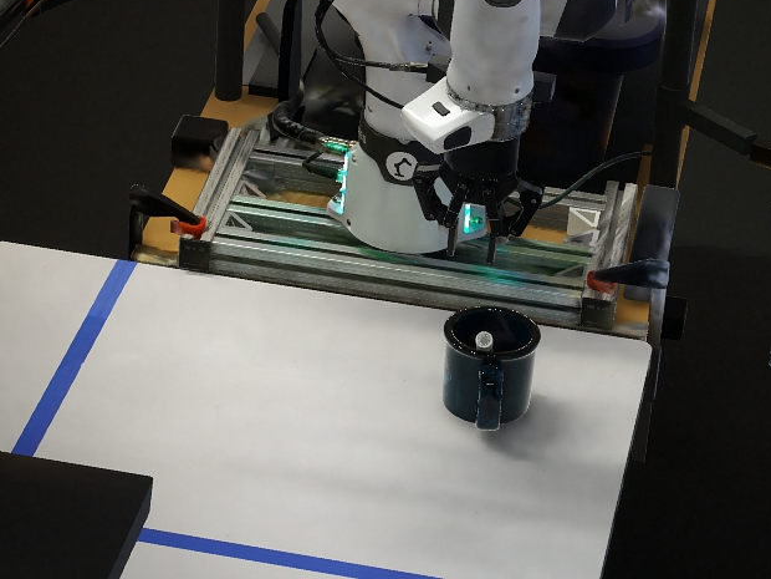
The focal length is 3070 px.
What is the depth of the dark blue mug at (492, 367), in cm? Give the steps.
Physical span ≈ 9.8 cm
Edge pixels: (444, 366), (534, 369)
Apparent span = √((534 - 444)² + (369 - 366)²) = 90 px
Distance from the camera = focal length · physical span / apparent span = 3070 · 9.8 / 90 = 334.3 cm
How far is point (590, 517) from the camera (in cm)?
319.7
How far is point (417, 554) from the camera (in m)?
3.119
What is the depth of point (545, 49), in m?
3.643
